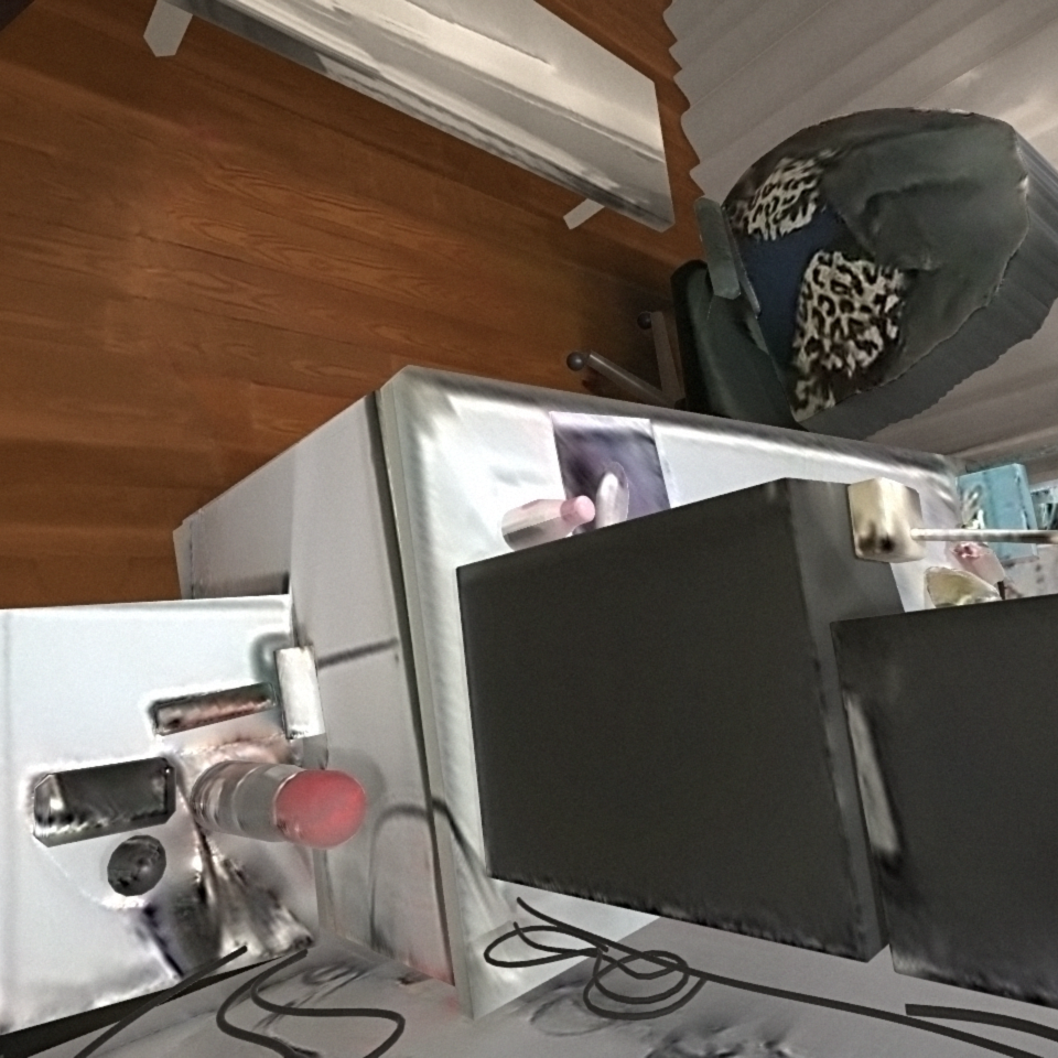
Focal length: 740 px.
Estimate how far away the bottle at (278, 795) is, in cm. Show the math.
True size ≈ 7.1 cm
Endpoints: (273, 841), (283, 764)
Apparent size = √((283 - 273)² + (841 - 764)²) = 78 px
Depth = focal length · true size / apparent size = 740 · 7.1 / 78 = 67.4 cm
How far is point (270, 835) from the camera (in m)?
0.69
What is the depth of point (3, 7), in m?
1.17
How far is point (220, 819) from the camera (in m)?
0.74
